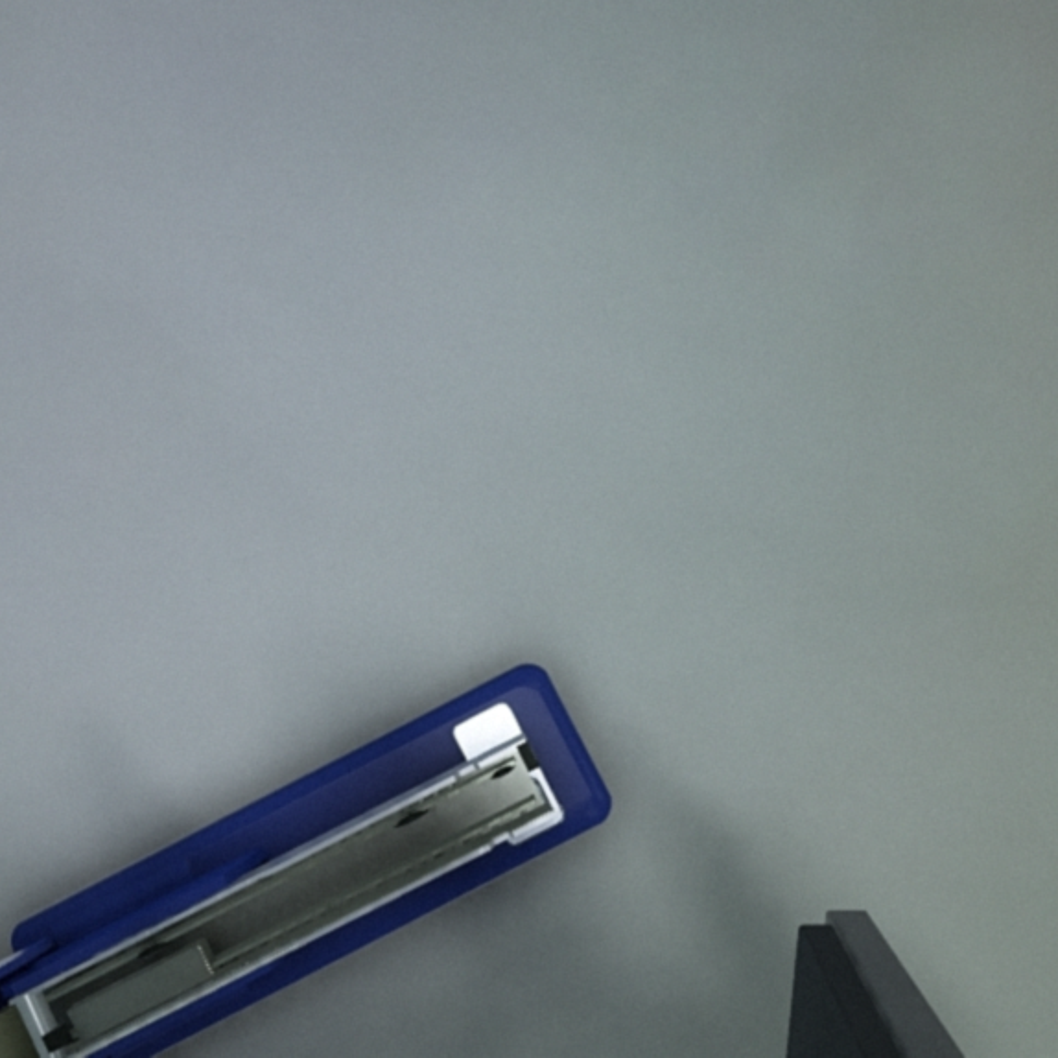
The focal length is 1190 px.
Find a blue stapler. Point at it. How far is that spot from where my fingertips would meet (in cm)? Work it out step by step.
Where the fingertips would meet: pixel (303, 1002), depth ~ 11.8 cm
Blue stapler: pixel (511, 743), depth ~ 21.9 cm
Forward = object depth - fingertip depth = 21.9 - 11.8 = 10.1 cm
Right of the fingertips ~ 2.7 cm
Down from the fingertips ~ -0.7 cm
Total distance = sqrt(forward**2 + right**2 + down**2) = sqrt(10.1**2 + 2.7**2 + (-0.7)**2) = 10.5 cm
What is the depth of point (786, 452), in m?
0.253
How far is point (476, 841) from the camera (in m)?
0.222
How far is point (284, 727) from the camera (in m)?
0.250
